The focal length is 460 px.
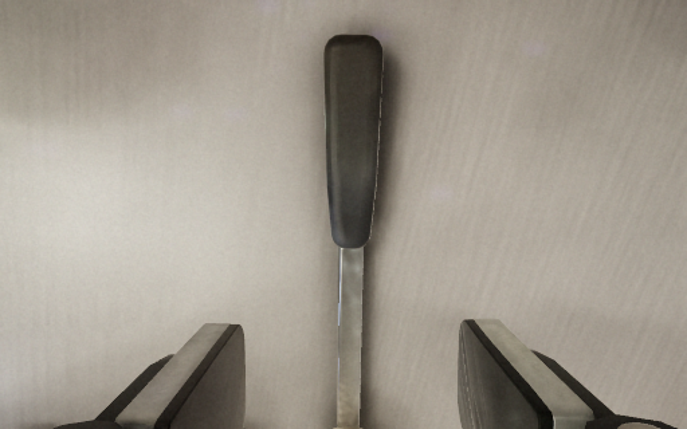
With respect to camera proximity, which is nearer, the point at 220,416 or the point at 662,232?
the point at 220,416

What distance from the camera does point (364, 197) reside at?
6.32 inches

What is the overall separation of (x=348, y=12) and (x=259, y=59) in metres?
0.034

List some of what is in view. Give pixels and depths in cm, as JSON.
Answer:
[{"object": "scoop", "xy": [353, 169], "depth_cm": 15.7}]

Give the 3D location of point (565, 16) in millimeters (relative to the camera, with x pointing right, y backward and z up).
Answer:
(76, -155, 67)

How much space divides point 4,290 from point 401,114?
17.8 centimetres

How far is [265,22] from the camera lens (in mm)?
155

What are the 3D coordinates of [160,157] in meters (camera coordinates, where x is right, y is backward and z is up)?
(-0.069, -0.171, 0.021)

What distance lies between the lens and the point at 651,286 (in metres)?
0.190

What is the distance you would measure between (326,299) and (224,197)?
6.0 centimetres

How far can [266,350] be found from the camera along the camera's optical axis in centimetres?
20.1

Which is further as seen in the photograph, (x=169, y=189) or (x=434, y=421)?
(x=434, y=421)

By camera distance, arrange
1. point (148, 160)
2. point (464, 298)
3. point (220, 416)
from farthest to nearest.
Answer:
1. point (464, 298)
2. point (148, 160)
3. point (220, 416)

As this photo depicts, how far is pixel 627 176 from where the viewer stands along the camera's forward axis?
17.4cm

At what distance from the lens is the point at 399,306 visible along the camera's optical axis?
0.193 metres

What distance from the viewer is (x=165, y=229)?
0.181 meters

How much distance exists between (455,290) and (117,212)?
14.0 cm

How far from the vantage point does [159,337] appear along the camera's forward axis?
19.8 cm
